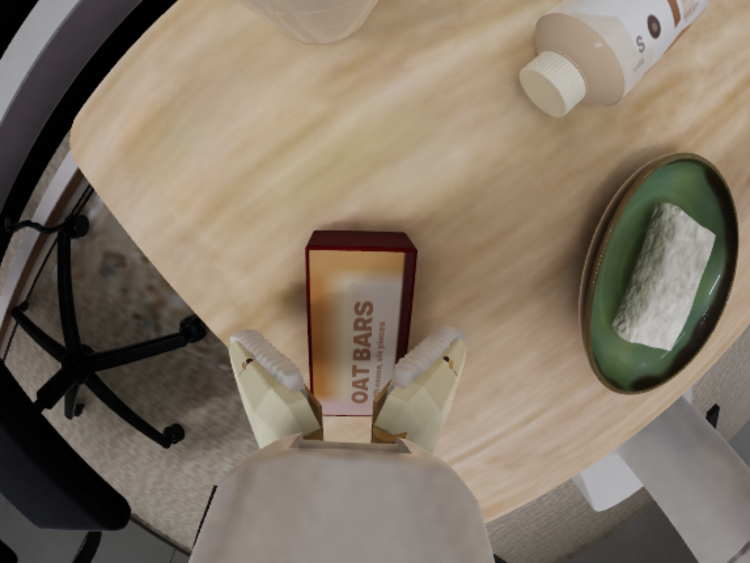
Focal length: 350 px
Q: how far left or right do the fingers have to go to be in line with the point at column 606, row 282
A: right: 19.6cm
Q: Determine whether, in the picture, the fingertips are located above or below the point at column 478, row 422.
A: above
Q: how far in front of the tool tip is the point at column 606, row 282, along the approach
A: about 1.7cm
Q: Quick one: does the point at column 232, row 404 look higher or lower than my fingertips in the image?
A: lower
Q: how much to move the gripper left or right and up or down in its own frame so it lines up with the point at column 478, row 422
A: right: 11.8cm / down: 10.6cm
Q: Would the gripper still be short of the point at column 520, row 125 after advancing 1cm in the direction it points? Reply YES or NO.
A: YES
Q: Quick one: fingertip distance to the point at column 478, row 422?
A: about 16.2cm
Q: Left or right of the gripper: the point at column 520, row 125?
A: right
